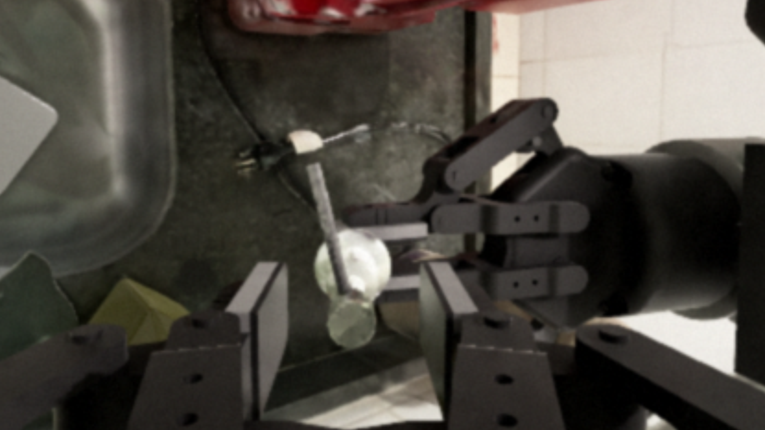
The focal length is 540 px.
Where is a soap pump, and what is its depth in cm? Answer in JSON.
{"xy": [349, 262], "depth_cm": 17.9}
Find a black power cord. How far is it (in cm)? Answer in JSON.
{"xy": [262, 152], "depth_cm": 53.2}
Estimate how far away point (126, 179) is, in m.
0.60
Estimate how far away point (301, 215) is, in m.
0.59
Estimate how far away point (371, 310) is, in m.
0.15
